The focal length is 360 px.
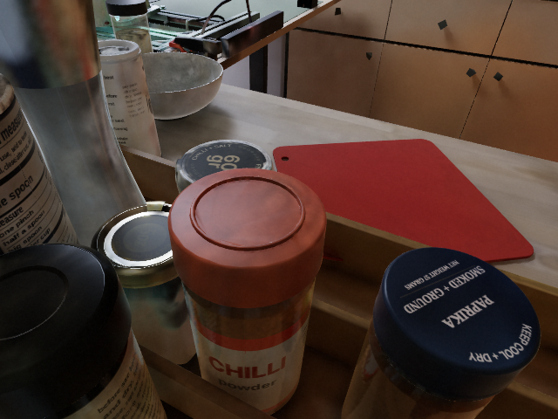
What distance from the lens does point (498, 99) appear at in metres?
1.519

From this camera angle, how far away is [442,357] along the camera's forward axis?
98 millimetres

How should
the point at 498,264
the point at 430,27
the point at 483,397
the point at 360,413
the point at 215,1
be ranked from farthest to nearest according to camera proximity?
the point at 430,27 > the point at 215,1 > the point at 498,264 > the point at 360,413 > the point at 483,397

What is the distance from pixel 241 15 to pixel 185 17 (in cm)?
14.3

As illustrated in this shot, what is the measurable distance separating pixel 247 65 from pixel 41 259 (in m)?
1.990

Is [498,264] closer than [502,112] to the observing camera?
Yes

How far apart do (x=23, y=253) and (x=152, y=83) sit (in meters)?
0.425

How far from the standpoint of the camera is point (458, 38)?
4.792ft

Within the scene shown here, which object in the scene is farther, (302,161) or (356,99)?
(356,99)

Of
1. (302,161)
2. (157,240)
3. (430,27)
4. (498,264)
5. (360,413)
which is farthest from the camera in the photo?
(430,27)

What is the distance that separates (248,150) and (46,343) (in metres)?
0.148

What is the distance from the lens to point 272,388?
0.160 metres

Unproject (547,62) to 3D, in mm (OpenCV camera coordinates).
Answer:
(1021, -559, 1378)

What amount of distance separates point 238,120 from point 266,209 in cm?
34.9

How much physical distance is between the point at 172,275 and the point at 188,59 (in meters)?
0.410

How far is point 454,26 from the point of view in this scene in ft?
4.733

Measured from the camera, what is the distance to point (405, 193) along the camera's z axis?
0.342m

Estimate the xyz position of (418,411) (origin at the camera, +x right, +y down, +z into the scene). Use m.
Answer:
(0.045, 0.065, 0.117)

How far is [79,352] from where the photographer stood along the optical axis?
0.299ft

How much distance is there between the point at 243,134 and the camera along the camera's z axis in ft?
1.393

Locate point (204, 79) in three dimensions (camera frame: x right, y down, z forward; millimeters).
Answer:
(-100, -173, 483)

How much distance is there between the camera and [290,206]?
5.03 inches

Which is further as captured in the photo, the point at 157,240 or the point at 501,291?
the point at 157,240
